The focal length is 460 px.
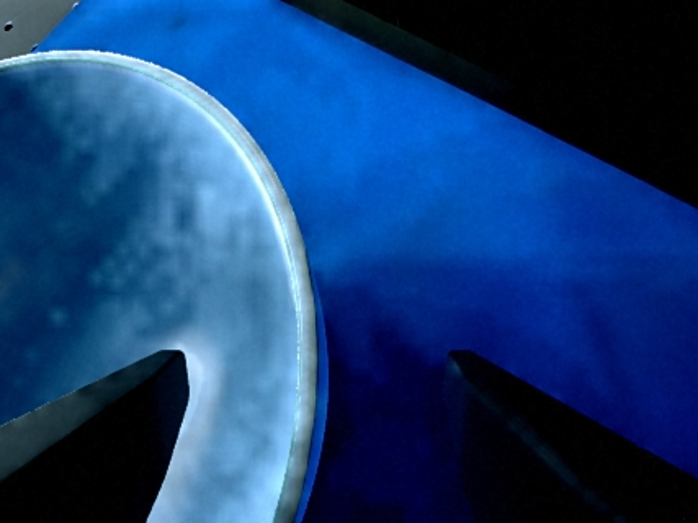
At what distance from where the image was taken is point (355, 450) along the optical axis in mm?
133

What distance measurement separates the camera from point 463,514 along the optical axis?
0.407 ft

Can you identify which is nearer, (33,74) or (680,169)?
(33,74)

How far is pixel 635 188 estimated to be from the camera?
0.14 meters

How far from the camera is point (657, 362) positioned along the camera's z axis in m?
0.13

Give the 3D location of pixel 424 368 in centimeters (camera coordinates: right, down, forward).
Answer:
(2.2, 3.2, 13.7)

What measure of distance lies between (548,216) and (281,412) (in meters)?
0.10

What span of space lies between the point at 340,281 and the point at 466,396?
86 mm

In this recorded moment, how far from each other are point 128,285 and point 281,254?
72mm

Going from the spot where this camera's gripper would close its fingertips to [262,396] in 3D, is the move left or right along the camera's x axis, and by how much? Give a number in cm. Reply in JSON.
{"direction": "left", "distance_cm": 1.9}

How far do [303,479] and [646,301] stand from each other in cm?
11.4

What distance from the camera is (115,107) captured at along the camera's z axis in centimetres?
11.4

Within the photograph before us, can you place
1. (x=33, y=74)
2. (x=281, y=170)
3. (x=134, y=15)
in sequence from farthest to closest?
1. (x=134, y=15)
2. (x=281, y=170)
3. (x=33, y=74)

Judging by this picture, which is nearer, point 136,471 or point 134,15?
point 136,471

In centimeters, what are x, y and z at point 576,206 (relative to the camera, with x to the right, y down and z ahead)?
(7.0, -1.7, 14.3)

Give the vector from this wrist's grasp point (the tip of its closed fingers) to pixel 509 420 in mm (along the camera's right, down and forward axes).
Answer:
(26, -2, -28)

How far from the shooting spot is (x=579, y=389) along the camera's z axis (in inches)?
4.99

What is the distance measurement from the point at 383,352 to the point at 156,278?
81 millimetres

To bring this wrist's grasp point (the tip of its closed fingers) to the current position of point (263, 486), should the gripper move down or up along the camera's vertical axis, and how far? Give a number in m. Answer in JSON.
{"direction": "down", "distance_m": 0.037}

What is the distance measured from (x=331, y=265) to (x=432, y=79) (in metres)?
0.08

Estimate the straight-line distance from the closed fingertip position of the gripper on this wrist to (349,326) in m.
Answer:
0.06

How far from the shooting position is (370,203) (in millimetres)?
158

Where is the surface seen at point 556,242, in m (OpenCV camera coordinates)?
(0.063, -0.006, 0.140)

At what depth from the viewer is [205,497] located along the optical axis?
0.13 meters

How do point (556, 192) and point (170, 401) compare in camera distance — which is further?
point (556, 192)

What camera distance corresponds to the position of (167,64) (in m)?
0.20

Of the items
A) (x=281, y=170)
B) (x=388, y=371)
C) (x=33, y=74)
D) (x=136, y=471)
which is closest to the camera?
(x=136, y=471)
